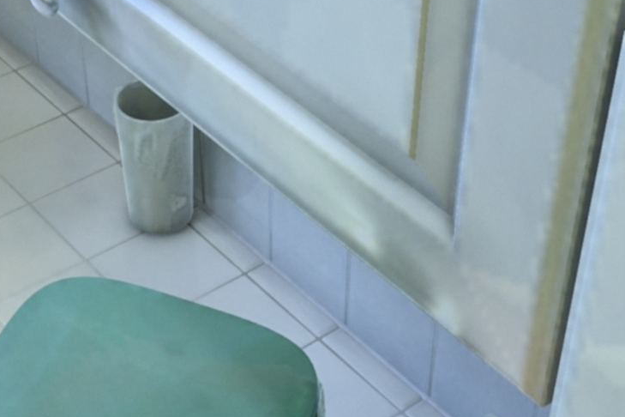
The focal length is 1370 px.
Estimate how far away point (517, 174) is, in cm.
51.6
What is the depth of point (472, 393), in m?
1.15
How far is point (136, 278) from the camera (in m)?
1.34
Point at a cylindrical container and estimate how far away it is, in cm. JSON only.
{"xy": [166, 145], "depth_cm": 131.7}
